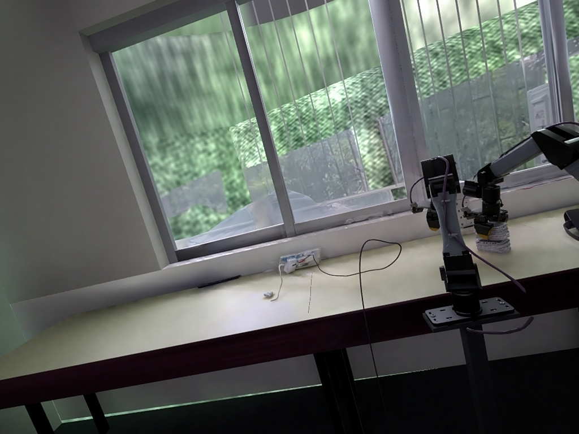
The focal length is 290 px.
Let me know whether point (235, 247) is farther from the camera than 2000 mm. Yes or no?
No.
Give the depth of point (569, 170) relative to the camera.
Approximately 804 mm.
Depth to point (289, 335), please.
Approximately 1020 mm.
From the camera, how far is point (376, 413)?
Approximately 1438 mm.
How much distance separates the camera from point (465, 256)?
Approximately 759 mm.
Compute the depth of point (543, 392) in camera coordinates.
Approximately 1316 mm.
